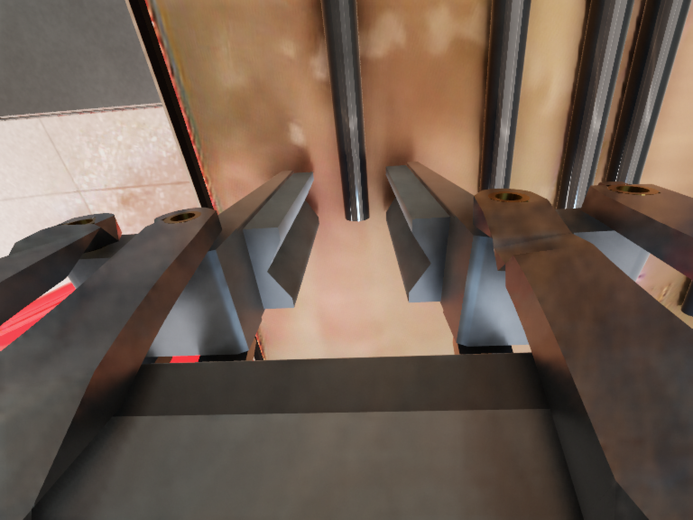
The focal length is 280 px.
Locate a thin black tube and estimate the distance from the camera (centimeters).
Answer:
(343, 100), 9.1 centimeters

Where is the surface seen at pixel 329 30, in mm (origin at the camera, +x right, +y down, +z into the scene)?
(-5, -68, 82)

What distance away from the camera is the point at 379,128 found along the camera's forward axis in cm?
10.3

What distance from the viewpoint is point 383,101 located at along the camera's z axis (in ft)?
0.33

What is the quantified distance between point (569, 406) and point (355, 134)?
95 millimetres

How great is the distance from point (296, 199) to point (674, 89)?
5.28 inches

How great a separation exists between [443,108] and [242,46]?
71 millimetres

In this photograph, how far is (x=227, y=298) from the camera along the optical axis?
0.05m

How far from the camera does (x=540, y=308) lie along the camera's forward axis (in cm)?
2.2

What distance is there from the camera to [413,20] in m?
0.09

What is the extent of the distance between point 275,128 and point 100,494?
0.11 metres

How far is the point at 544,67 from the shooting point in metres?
0.09

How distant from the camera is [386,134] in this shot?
0.10 meters

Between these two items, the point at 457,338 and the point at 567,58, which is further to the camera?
the point at 567,58

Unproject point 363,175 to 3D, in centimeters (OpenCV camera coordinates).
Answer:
(0.6, -3.1, 10.3)

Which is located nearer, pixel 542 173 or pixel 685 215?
pixel 685 215

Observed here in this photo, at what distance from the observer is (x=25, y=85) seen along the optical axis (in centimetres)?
28.8
